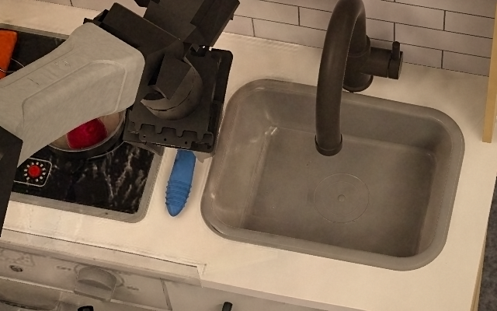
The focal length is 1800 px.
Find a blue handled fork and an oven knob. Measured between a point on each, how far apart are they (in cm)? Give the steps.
Blue handled fork: pixel (181, 174), depth: about 178.1 cm
Oven knob: pixel (102, 281), depth: about 180.1 cm
Difference across the image: about 13.4 cm
Depth difference = 180.1 - 178.1 = 2.0 cm
Distance = sqrt(difference across the image^2 + depth difference^2) = sqrt(13.4^2 + 2.0^2) = 13.5 cm
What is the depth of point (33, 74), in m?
1.41
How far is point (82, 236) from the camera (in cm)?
177.5
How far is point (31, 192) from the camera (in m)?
1.80
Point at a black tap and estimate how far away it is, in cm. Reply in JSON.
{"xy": [397, 57], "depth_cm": 177.9}
